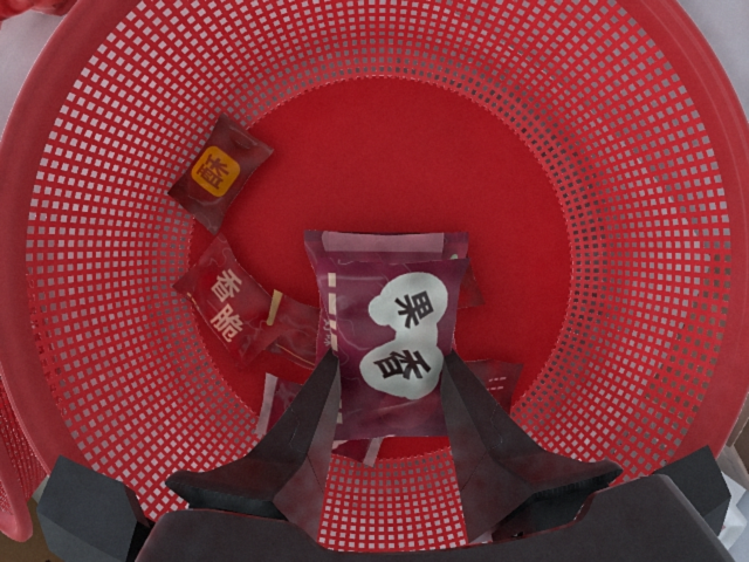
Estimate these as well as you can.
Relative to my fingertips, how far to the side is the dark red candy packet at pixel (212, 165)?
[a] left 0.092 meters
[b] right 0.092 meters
a
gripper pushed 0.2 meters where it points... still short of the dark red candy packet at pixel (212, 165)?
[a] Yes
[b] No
b
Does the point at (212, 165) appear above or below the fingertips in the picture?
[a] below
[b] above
b
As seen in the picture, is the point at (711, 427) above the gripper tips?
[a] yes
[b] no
b
